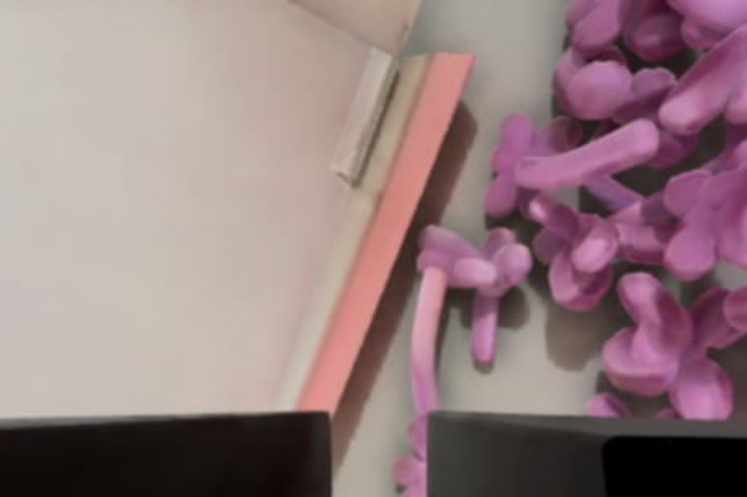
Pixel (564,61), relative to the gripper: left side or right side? right
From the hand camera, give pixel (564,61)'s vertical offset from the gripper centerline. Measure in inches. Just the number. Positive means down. -2.7
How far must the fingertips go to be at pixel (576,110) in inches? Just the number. 4.7
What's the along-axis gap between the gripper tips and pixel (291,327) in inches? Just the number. 4.1
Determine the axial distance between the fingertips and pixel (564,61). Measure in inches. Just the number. 3.8
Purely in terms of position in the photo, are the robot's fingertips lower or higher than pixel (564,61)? lower
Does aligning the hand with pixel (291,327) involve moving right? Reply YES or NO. NO
